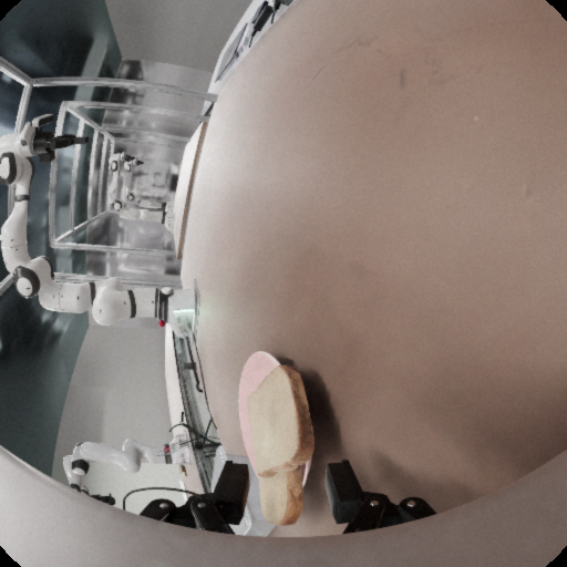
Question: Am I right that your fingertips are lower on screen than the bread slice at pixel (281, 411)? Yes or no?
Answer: yes

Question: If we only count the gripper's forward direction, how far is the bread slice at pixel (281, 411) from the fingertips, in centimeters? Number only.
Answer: 7

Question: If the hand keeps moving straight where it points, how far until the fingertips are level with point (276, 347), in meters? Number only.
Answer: 0.19

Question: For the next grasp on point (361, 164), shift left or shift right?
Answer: right

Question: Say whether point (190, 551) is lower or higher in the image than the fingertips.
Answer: lower

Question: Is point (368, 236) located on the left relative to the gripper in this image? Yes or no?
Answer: no

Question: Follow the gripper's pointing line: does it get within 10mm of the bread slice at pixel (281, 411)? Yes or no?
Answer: no

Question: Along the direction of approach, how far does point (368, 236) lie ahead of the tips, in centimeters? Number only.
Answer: 3

